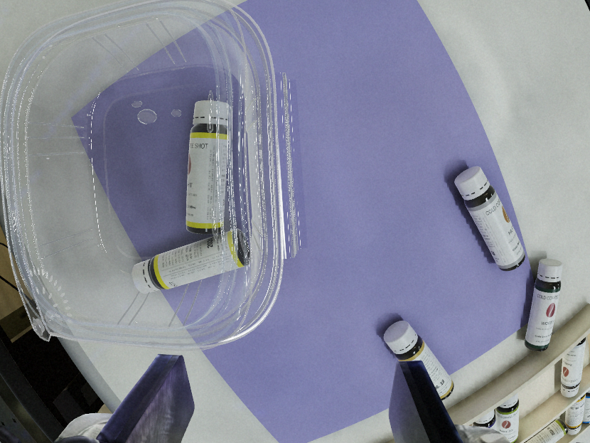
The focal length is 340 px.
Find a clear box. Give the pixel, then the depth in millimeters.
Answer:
[168, 69], 123 millimeters

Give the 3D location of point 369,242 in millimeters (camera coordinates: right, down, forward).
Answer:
(50, 14, 221)

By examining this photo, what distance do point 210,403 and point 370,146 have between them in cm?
23.7

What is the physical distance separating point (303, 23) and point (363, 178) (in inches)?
4.38

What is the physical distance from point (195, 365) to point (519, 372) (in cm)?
28.0

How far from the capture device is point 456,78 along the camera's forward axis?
0.658 ft

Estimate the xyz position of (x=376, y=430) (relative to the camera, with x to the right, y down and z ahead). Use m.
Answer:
(0.071, 0.187, 0.253)

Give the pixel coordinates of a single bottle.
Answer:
(575,355)

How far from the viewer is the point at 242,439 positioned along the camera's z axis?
0.254 metres

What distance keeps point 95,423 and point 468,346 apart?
0.872ft

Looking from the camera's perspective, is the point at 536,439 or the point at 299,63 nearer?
the point at 299,63

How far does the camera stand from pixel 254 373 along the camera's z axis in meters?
0.238

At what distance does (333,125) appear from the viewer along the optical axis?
0.680 feet

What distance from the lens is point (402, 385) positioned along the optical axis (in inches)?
2.89

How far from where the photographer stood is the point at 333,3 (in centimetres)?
19.2

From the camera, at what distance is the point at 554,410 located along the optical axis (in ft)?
0.771

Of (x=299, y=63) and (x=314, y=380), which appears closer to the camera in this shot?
(x=299, y=63)

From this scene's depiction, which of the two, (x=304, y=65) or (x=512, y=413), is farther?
(x=512, y=413)

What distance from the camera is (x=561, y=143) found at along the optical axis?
8.22 inches
